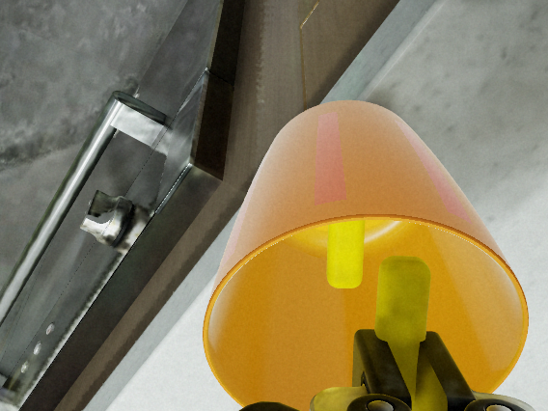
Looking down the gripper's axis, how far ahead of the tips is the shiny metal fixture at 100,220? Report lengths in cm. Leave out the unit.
31.0
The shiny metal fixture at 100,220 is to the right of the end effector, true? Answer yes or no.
no
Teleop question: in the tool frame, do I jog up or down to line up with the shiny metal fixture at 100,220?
down
